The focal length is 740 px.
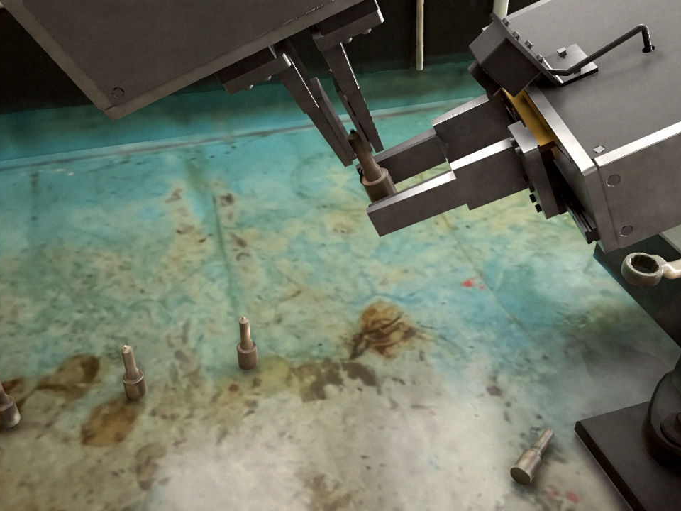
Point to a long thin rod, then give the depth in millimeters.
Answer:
[419,28], 797 millimeters

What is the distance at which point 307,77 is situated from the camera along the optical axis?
0.316m

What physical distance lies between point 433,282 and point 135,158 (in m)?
0.351

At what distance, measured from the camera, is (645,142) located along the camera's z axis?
0.270 metres

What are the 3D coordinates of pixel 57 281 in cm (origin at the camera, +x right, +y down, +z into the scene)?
(-23.0, 2.1, 61.2)

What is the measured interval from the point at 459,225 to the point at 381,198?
13.22 inches

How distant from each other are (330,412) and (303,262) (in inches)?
6.56

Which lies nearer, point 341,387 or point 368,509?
point 368,509

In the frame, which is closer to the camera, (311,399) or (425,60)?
(311,399)

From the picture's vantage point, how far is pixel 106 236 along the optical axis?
662 mm

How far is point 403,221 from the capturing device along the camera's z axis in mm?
343

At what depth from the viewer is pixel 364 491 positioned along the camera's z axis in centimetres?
45.1

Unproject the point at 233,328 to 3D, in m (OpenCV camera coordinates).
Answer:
(-0.082, 0.055, 0.567)

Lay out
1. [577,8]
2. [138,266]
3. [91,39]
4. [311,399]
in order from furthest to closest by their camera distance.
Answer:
[138,266]
[311,399]
[577,8]
[91,39]

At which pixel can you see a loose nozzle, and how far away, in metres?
[528,460], 0.452 metres

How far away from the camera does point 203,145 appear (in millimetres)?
793

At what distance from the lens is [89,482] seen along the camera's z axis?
0.458m

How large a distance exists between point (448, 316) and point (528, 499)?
0.169 metres

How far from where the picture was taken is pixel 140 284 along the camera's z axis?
1.996ft
